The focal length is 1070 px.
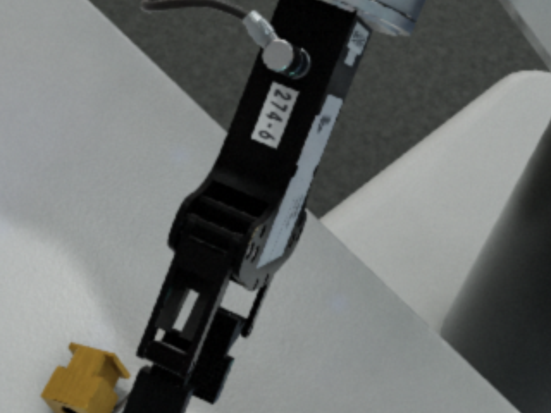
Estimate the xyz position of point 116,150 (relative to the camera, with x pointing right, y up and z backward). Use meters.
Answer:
(-0.079, 0.028, -0.530)

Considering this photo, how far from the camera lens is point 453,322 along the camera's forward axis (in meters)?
0.97

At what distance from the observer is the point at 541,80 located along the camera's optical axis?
119.6 centimetres

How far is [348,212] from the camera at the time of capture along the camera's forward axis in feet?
3.58

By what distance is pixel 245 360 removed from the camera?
0.48m

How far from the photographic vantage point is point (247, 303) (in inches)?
19.42

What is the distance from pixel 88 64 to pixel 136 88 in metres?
0.03

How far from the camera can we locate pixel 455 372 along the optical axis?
0.48 metres

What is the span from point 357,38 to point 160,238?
0.18 meters

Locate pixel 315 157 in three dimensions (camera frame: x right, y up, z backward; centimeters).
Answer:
(1.4, 1.7, -37.7)

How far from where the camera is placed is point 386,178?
1118mm

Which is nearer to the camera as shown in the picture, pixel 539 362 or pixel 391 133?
pixel 539 362

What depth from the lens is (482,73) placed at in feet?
5.06

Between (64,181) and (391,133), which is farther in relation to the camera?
(391,133)

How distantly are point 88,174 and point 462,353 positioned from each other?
52.5cm

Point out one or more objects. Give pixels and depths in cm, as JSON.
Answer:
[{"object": "slider", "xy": [81, 394], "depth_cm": 43.7}]

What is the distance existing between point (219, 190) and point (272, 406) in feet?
0.49
